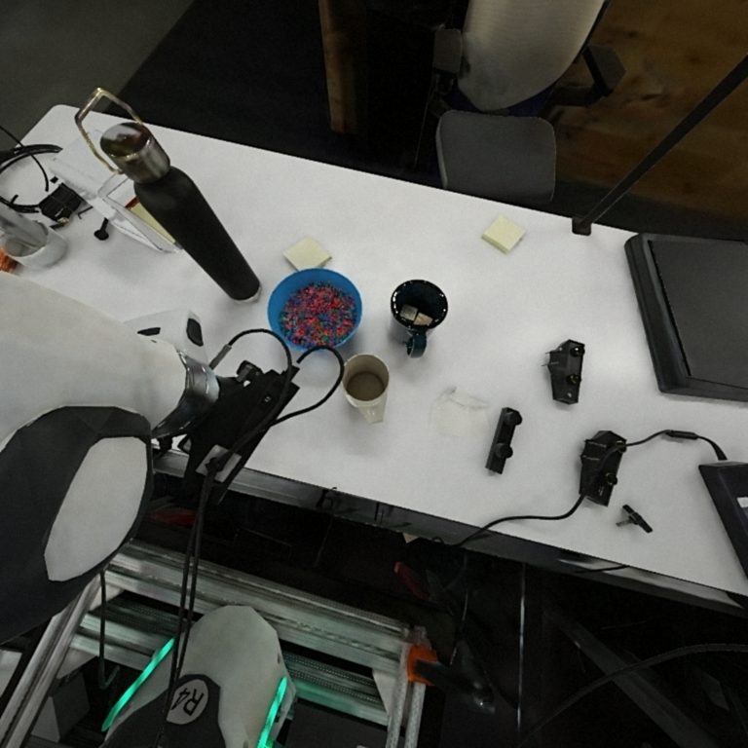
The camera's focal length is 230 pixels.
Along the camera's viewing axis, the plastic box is 40.5 centimetres out.
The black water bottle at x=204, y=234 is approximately 7.1 centimetres in width.
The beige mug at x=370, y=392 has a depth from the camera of 46.1 centimetres.
